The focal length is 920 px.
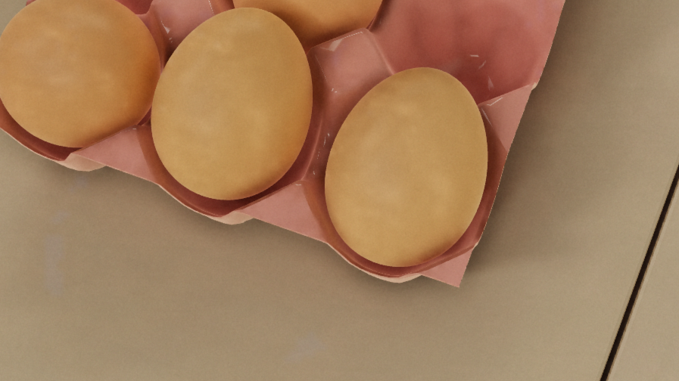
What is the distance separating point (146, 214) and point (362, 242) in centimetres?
8.0

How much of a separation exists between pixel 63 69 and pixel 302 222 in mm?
70

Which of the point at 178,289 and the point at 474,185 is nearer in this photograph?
the point at 474,185

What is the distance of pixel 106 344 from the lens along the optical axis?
0.837ft

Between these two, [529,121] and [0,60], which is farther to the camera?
[529,121]

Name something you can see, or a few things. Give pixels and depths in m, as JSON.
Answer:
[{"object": "egg", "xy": [247, 63], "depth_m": 0.221}]

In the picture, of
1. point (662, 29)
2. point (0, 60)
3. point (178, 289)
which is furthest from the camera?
point (662, 29)

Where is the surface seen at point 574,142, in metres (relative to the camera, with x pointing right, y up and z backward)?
(0.070, 0.014, -0.274)

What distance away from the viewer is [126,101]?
0.781 ft

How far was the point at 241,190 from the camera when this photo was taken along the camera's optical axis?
0.235 metres

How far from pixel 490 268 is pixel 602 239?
0.033 meters

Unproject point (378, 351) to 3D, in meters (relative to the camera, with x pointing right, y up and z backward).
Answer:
(0.011, -0.043, -0.249)

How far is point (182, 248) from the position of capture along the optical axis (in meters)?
0.267

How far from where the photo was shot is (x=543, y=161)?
0.272m

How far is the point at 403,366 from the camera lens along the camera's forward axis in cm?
24.6

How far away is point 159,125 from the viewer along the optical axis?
23.1cm

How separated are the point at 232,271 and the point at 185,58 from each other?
0.067 meters

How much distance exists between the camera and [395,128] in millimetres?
213
